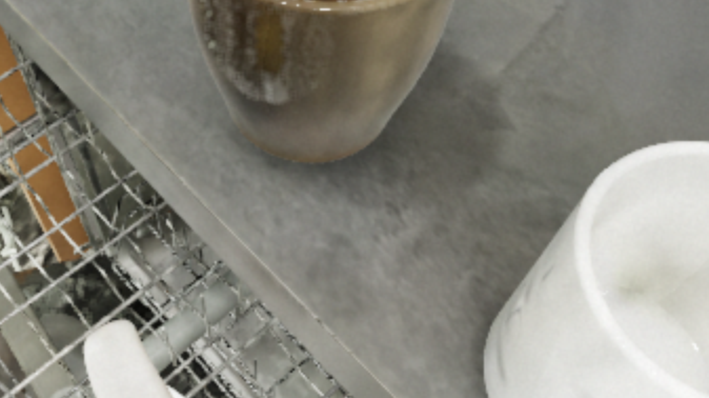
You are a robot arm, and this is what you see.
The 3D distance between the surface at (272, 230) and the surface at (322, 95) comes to 69 mm.
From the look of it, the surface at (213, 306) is 584 mm from the camera.
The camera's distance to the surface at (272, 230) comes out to 310 mm.
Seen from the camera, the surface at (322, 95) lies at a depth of 265 mm.
